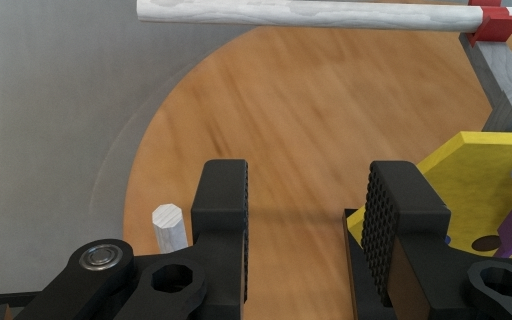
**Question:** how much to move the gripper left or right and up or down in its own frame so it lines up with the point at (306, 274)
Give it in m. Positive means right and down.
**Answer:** [0.026, 0.165]

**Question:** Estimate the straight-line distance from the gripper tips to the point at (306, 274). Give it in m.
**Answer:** 0.245

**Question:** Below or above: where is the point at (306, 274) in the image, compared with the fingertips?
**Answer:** Below

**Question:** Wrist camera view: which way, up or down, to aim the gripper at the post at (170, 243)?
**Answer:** down

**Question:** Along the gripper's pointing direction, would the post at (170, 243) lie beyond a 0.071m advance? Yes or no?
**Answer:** Yes

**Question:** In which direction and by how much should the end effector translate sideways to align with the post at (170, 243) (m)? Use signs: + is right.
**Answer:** -0.058

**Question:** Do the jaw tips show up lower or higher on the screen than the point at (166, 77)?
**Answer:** Lower

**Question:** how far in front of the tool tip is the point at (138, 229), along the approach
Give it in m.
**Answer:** 0.211

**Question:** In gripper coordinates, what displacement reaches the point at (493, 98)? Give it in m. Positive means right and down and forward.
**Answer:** [0.090, 0.016, 0.112]

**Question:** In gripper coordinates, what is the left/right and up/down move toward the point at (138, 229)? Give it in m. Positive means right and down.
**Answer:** [-0.097, 0.150]

